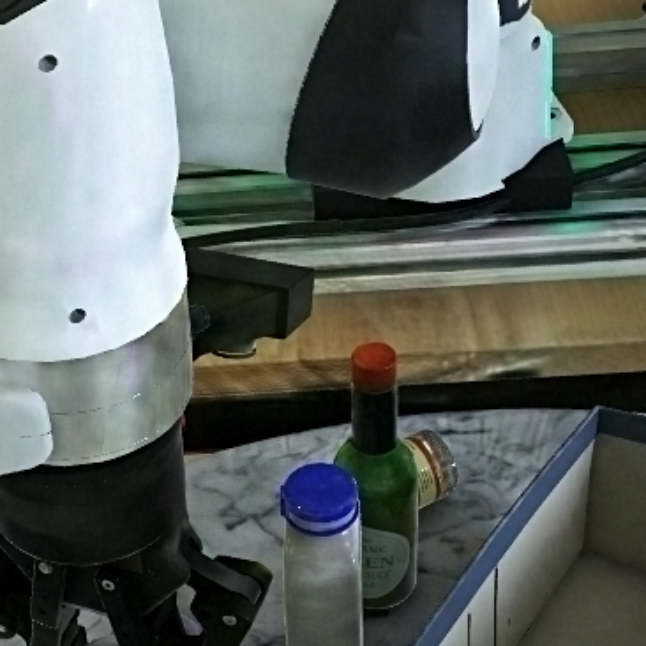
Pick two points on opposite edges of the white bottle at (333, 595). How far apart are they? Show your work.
Real size ≈ 4.1 cm
Opposite edges: (284, 597), (361, 595)
Size in pixels = sqrt((361 - 284)^2 + (597 - 595)^2) = 77 px
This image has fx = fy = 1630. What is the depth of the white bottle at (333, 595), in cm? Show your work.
Depth = focal length * real size / size in pixels = 1630 * 4.1 / 77 = 86.8 cm
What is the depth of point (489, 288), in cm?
109.5
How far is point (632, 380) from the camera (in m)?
1.092
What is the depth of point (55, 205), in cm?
48.0
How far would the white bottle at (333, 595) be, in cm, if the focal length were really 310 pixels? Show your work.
Depth = focal length * real size / size in pixels = 310 * 4.1 / 77 = 16.5 cm
